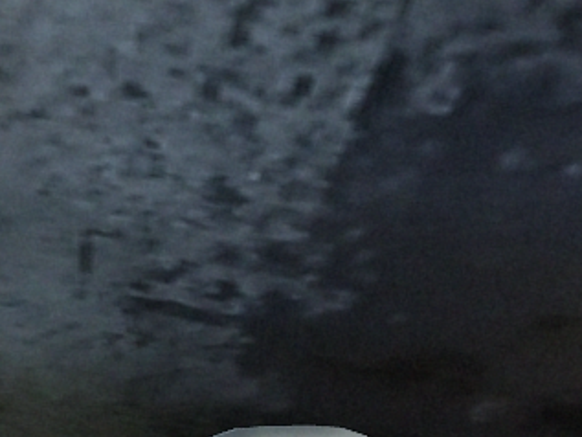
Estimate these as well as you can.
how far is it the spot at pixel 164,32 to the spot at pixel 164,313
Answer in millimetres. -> 127
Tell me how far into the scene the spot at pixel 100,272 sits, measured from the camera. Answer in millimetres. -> 271
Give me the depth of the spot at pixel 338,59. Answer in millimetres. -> 190
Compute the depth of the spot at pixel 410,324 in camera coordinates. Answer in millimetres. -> 286
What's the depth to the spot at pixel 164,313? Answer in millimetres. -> 291
